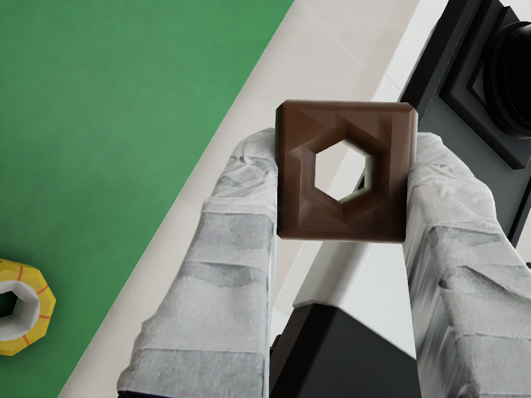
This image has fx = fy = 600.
Q1. Can I get the width of the brown square block in cm?
A1. 2.3

Q2. What is the depth value of the yellow octagonal ring in cm?
A2. 19.3

